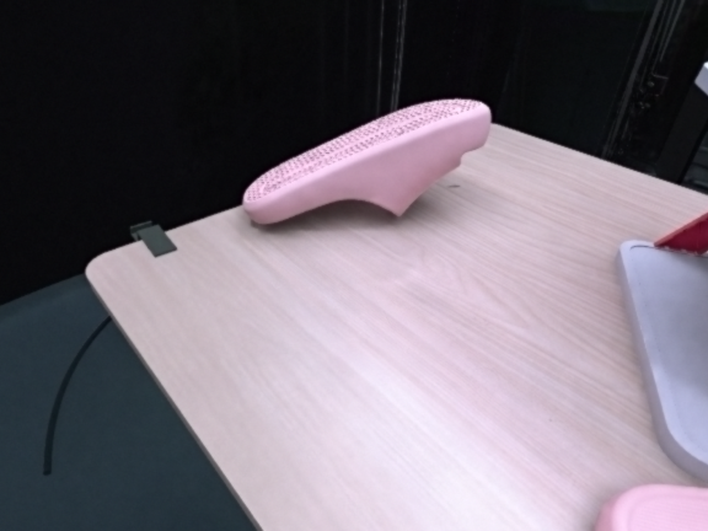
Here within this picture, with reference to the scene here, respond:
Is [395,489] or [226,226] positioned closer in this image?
[395,489]

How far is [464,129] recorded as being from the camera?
43.7cm

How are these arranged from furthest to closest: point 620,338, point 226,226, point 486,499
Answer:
point 226,226, point 620,338, point 486,499

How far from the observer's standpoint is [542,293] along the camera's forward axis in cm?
40.8

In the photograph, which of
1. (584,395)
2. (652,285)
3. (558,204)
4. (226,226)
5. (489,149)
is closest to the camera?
(584,395)

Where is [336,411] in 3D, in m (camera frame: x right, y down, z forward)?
(-0.012, 0.092, 0.303)

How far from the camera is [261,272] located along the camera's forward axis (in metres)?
0.41

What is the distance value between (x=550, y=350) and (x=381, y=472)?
162mm

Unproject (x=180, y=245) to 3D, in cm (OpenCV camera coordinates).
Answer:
(-16.3, -1.9, 44.3)

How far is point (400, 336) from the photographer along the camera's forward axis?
35.9 centimetres

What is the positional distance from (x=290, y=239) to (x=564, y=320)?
0.25m

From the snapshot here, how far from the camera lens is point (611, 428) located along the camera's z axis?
302 mm

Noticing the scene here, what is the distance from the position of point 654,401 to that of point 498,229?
22.1cm

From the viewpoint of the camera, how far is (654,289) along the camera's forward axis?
0.40 metres

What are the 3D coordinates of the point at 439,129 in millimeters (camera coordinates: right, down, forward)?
(76, -122, 432)

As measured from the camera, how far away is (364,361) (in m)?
0.34

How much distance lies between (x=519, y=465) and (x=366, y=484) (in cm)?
8.9

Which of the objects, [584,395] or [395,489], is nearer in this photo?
[395,489]

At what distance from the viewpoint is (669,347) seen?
0.34m

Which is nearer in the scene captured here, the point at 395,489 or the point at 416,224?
the point at 395,489

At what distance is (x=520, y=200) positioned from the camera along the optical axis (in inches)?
21.26

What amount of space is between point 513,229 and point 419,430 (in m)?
0.27

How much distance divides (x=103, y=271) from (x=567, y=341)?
381mm
